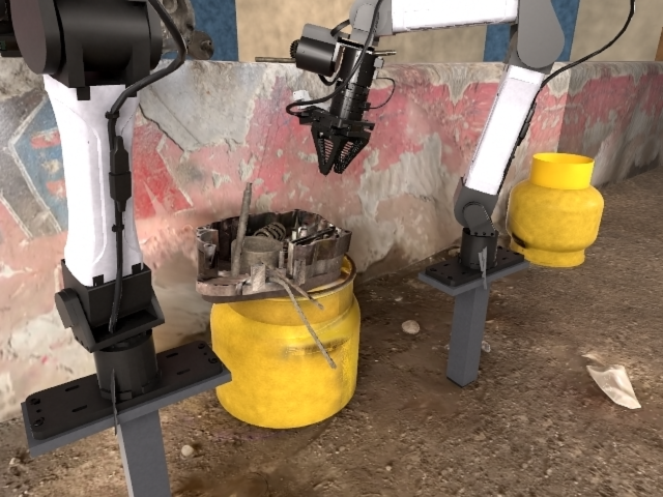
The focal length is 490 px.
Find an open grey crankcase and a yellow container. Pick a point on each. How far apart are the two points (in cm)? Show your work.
Open grey crankcase: pixel (274, 275), depth ≈ 73.4 cm
Yellow container: pixel (555, 232), depth ≈ 143.4 cm
Difference in the image plane ≈ 75.4 cm
Depth difference = 143.4 - 73.4 = 70.0 cm
Total distance = sqrt(difference in the image plane^2 + depth difference^2) = sqrt(75.4^2 + 70.0^2) = 102.9 cm
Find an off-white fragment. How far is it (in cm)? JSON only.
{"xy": [608, 383], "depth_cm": 91.9}
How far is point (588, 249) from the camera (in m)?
1.64
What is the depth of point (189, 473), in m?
0.75
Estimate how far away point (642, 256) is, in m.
1.58
